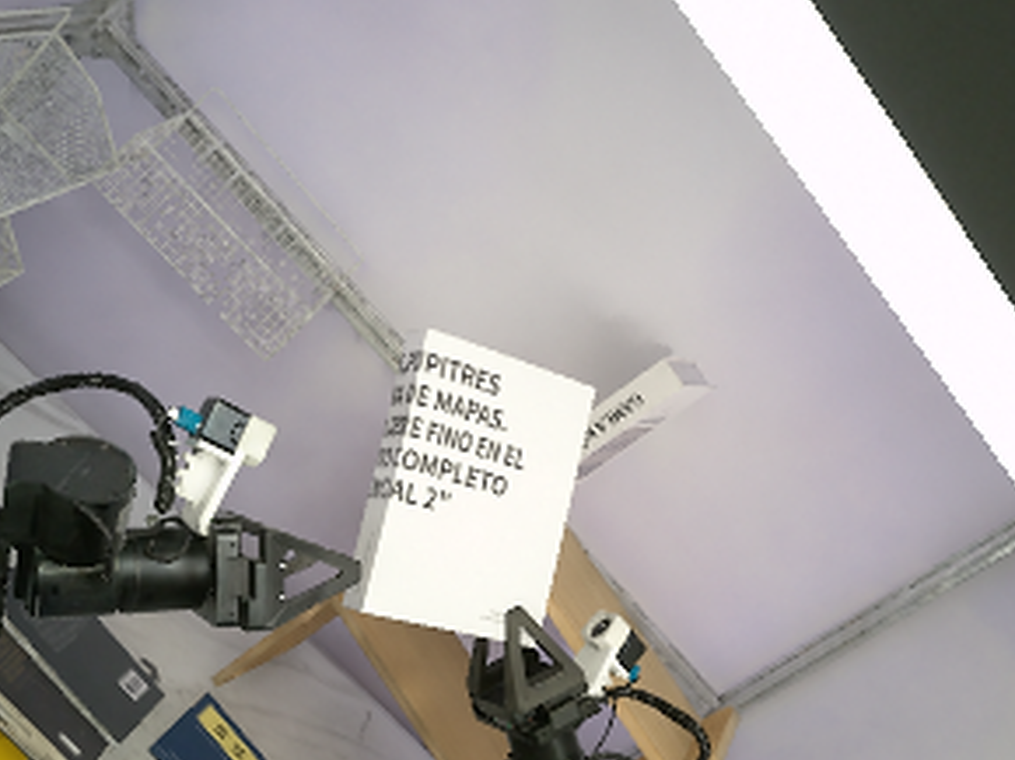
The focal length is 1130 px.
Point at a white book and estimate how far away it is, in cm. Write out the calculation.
Position in the image: (467, 548)
Edges: (439, 626), (502, 354)
Size in the image = sqrt((502 - 439)^2 + (626 - 354)^2) = 279 px
True size: about 21.5 cm
Depth = focal length * true size / size in the image = 1130 * 21.5 / 279 = 87.1 cm
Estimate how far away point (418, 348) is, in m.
0.843
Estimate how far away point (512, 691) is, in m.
0.878
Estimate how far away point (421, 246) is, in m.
1.358
